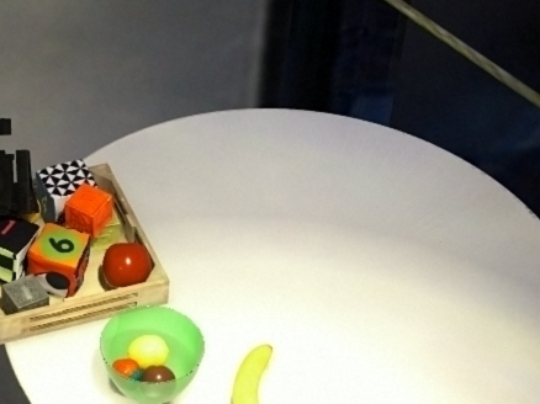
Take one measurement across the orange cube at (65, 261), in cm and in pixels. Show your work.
True size ≈ 9.4 cm
Endpoints: (28, 252), (86, 267)
Size in the image = √((86 - 28)² + (267 - 252)²) = 60 px
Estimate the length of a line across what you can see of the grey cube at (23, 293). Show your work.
True size ≈ 7.0 cm
Endpoints: (1, 299), (44, 288)
Size in the image = √((44 - 1)² + (299 - 288)²) = 44 px
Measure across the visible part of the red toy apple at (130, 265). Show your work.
True size ≈ 7.5 cm
Endpoints: (102, 265), (151, 265)
Size in the image = 151 - 102 = 49 px
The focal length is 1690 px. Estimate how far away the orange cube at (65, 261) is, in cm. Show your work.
Distance from the camera = focal length × true size / size in the image = 1690 × 9.4 / 60 = 264.8 cm
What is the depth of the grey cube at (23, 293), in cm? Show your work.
Distance from the camera = focal length × true size / size in the image = 1690 × 7.0 / 44 = 268.9 cm
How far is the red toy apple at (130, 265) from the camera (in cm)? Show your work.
Distance from the camera = focal length × true size / size in the image = 1690 × 7.5 / 49 = 258.7 cm
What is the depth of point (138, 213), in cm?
277.8
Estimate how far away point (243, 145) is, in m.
2.910
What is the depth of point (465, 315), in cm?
262.1
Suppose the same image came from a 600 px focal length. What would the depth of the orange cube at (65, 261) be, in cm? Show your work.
Distance from the camera = focal length × true size / size in the image = 600 × 9.4 / 60 = 94.0 cm
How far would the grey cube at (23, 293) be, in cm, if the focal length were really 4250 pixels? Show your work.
Distance from the camera = focal length × true size / size in the image = 4250 × 7.0 / 44 = 676.1 cm
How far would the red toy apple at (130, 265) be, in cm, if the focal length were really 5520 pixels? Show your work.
Distance from the camera = focal length × true size / size in the image = 5520 × 7.5 / 49 = 844.9 cm
